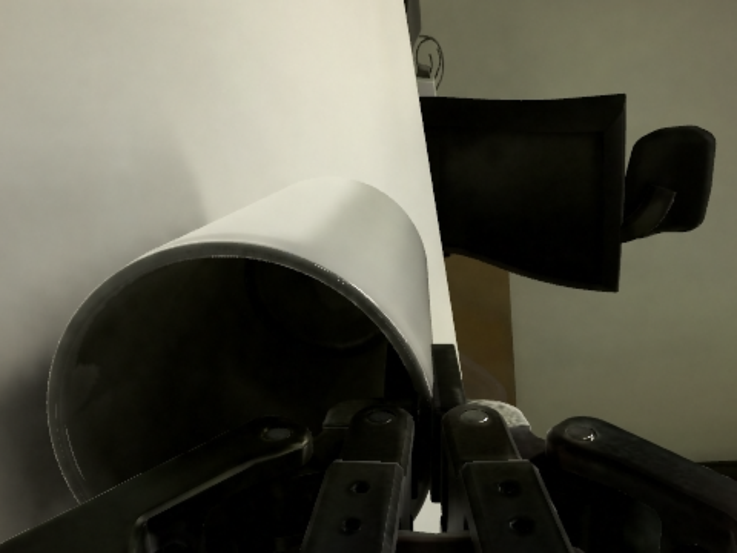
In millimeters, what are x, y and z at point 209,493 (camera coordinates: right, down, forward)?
(-25, 34, 119)

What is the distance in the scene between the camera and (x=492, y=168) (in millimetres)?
1285

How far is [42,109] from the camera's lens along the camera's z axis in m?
0.19

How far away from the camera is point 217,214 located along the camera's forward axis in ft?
0.94

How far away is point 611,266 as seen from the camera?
1356 millimetres

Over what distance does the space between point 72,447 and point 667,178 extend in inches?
48.38

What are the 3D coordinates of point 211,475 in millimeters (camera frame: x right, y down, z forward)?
(-25, 32, 121)

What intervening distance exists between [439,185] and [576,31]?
2.716 feet

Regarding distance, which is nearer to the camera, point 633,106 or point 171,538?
point 171,538

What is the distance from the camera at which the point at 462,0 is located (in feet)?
6.21

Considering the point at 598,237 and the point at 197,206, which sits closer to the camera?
the point at 197,206

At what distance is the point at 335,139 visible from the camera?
0.47 metres

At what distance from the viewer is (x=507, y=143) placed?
1244 millimetres

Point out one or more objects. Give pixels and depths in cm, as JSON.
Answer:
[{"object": "black chair", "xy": [490, 208], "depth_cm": 135.0}]

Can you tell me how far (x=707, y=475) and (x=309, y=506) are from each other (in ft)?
0.22

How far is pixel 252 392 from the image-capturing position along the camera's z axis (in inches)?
9.57

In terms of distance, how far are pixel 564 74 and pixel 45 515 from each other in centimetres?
196.8

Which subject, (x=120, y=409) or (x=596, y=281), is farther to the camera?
(x=596, y=281)
